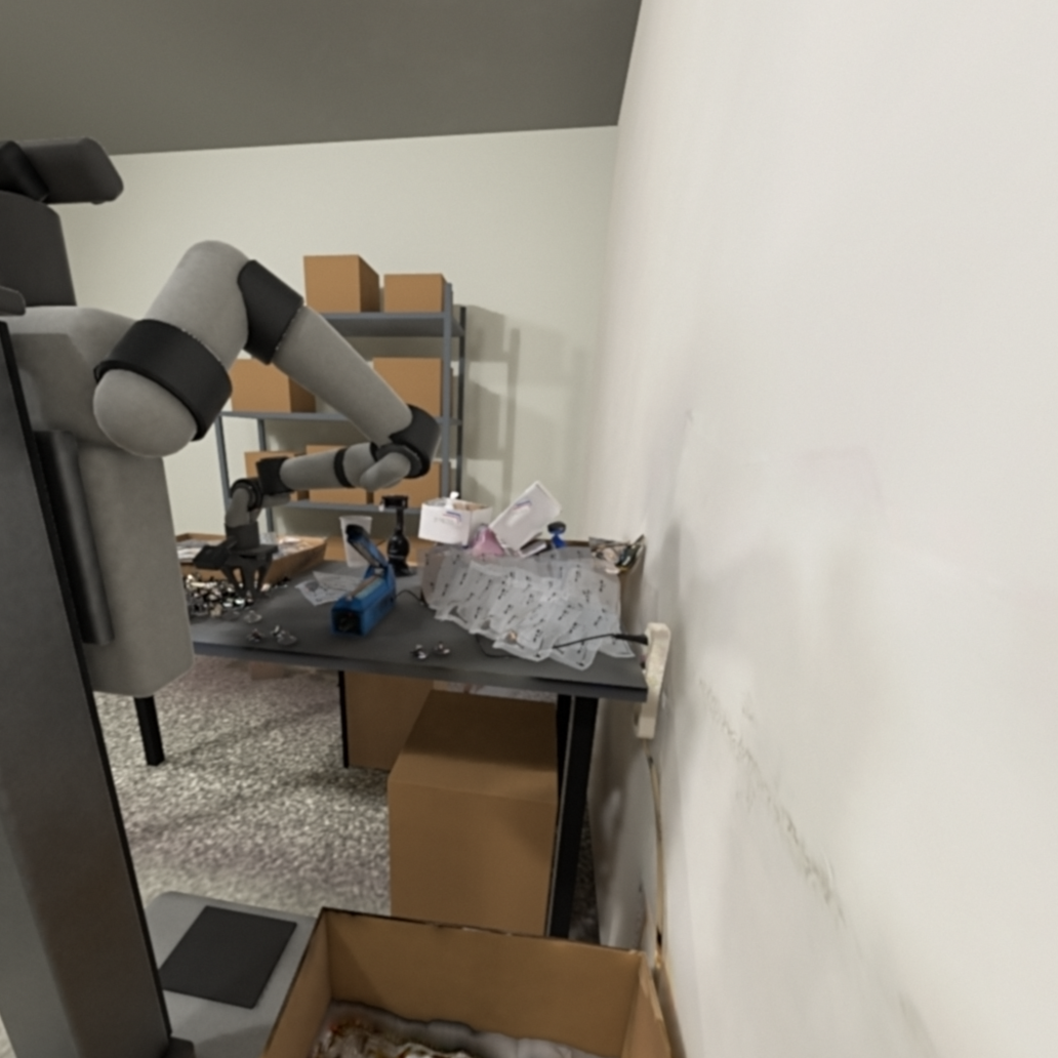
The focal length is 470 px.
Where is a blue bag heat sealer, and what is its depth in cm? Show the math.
Pixel: (368, 604)
Endpoints: (358, 635), (374, 545)
Apparent size = sqrt((374 - 358)^2 + (635 - 545)^2) = 91 px
Actual size ≈ 17.9 cm
Depth = focal length * actual size / apparent size = 470 * 17.9 / 91 = 92.5 cm
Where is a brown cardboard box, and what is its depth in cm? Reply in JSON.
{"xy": [476, 966], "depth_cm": 65.7}
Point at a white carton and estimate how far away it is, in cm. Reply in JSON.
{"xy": [445, 523], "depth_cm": 111.0}
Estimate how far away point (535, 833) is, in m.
0.959
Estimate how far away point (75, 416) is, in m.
0.460
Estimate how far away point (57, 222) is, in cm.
46.1
